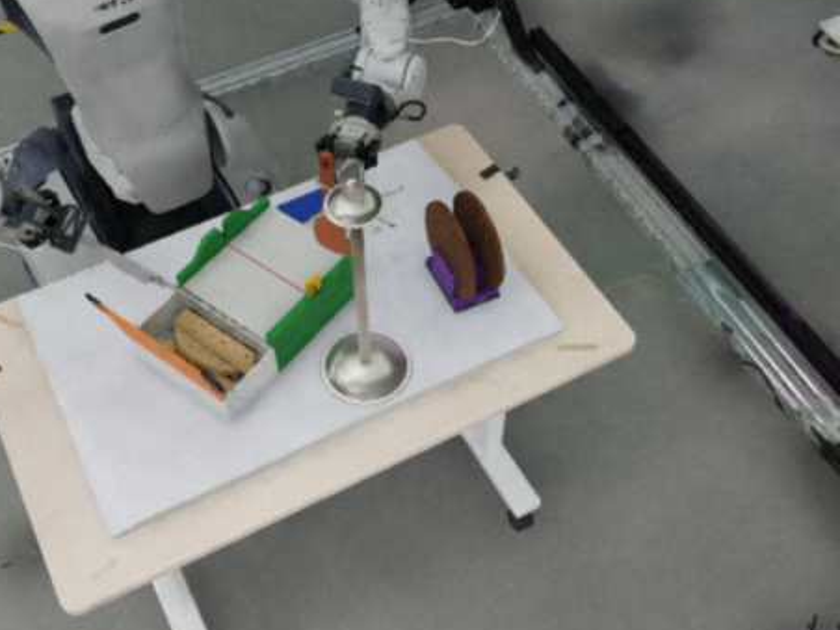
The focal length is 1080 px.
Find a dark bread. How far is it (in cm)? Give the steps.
Location: (437, 222)
Edges: (428, 204), (473, 294)
Apparent size = √((473 - 428)² + (294 - 204)²) = 101 px
Actual size ≈ 16.9 cm
Distance from the camera = focal length · actual size / apparent size = 1080 · 16.9 / 101 = 180.7 cm
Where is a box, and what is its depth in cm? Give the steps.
Location: (190, 380)
Edges: (156, 370), (203, 302)
Apparent size = √((203 - 156)² + (370 - 302)²) = 83 px
Actual size ≈ 13.3 cm
Distance from the camera = focal length · actual size / apparent size = 1080 · 13.3 / 83 = 173.1 cm
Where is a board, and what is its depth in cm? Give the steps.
Location: (288, 294)
Edges: (212, 228), (327, 324)
Apparent size = √((327 - 212)² + (324 - 228)²) = 150 px
Actual size ≈ 24.6 cm
Distance from the camera = focal length · actual size / apparent size = 1080 · 24.6 / 150 = 177.1 cm
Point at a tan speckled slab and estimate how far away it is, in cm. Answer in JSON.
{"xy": [190, 316], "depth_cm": 178.1}
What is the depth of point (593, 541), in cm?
224.7
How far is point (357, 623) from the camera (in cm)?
216.2
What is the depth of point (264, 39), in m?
3.261
